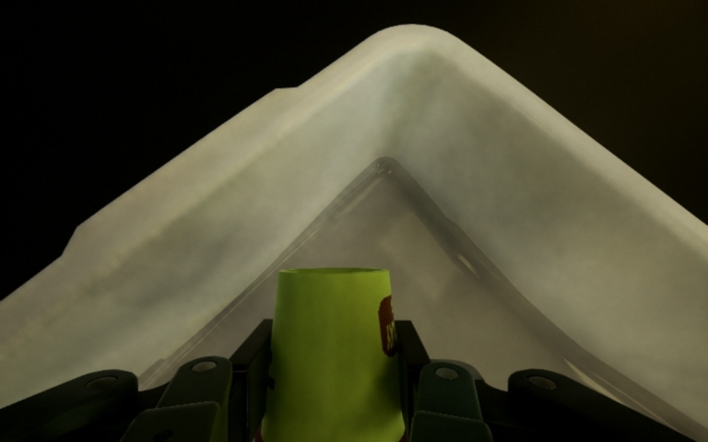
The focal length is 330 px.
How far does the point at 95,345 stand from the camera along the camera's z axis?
0.126m

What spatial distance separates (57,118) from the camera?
8.80 inches

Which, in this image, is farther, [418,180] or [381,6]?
[381,6]

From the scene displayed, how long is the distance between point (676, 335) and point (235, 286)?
0.236 meters

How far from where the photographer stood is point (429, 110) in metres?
0.186

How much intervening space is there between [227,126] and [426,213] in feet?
0.495

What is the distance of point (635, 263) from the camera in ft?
0.527

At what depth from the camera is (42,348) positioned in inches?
4.11

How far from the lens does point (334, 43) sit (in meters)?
0.285

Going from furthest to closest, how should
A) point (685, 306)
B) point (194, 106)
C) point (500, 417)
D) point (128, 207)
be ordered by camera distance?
point (194, 106)
point (685, 306)
point (128, 207)
point (500, 417)

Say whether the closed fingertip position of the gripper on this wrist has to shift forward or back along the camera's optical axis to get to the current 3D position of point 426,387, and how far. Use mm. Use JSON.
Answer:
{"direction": "back", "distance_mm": 53}

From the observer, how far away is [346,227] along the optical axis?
0.738 feet

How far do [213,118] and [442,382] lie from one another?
0.238 meters

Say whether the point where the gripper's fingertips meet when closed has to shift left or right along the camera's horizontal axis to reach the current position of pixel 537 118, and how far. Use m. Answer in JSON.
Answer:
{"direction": "right", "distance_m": 0.091}

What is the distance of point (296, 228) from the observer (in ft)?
0.676

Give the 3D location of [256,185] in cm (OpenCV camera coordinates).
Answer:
(-4.1, -1.5, 14.0)

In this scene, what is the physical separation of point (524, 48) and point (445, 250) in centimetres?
23.3

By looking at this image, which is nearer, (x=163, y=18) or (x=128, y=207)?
(x=128, y=207)

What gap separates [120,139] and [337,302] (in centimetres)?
22.0

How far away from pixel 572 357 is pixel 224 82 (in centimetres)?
31.4

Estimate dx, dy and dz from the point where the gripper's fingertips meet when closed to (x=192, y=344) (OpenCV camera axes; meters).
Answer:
(-0.085, 0.024, 0.065)

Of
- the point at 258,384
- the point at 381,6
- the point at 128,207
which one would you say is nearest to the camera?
the point at 258,384

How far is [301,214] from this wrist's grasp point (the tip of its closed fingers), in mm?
97

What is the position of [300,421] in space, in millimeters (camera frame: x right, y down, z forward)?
(-14, 53, 87)

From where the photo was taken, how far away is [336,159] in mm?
188

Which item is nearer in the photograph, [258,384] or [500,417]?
[500,417]

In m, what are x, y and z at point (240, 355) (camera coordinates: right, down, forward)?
(-0.030, 0.035, 0.086)
